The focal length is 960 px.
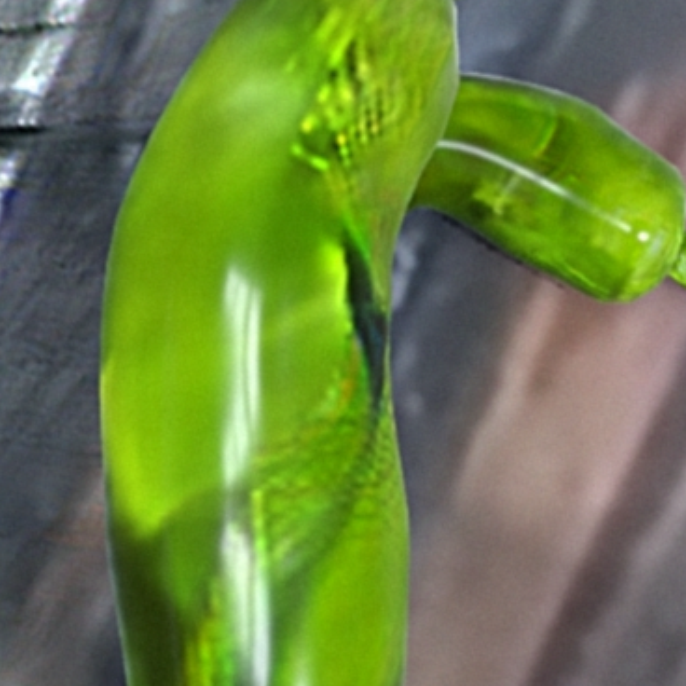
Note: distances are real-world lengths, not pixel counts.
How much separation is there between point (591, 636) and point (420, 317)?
109 millimetres

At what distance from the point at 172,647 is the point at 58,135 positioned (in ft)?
0.692

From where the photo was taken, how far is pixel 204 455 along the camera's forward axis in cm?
10.5

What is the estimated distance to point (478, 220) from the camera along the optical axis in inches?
10.35

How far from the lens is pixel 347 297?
108 millimetres

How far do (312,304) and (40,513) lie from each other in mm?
202

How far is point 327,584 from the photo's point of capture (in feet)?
0.340

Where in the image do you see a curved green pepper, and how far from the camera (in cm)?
[509,146], 25.0 cm

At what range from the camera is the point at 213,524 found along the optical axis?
10.3 cm

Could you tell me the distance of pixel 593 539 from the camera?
0.937 ft

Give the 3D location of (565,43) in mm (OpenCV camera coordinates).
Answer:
(63, -84, 292)

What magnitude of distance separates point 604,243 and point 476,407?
2.44 inches

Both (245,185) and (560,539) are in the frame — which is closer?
(245,185)

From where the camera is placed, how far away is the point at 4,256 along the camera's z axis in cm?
27.9

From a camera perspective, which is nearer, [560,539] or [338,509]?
[338,509]

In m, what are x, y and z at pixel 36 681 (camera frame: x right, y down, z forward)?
(-0.094, 0.103, 0.277)

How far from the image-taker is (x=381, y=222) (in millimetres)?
112
